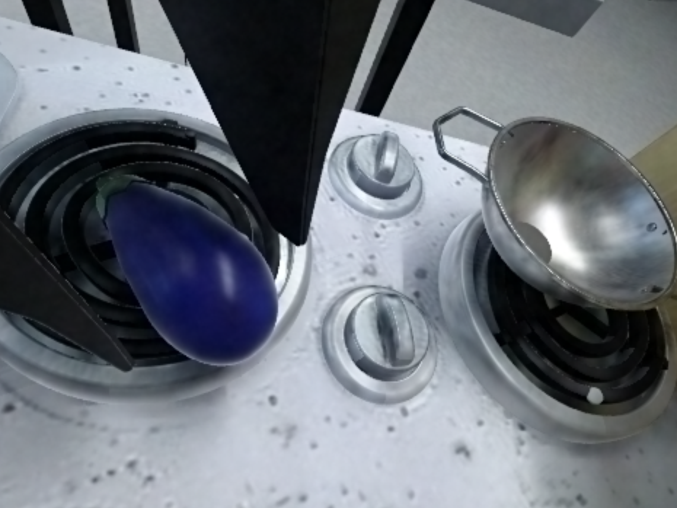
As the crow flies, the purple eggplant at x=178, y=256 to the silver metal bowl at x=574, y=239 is 0.193 metres.
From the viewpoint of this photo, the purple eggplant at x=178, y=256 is 0.097 metres away.
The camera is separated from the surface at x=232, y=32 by 0.086 metres.
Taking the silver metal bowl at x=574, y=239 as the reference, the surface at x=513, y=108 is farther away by 1.279 metres.
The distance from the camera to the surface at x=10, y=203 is 0.130 metres.
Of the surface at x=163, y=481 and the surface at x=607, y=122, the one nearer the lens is the surface at x=163, y=481.
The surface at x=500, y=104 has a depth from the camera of 1.469 metres.
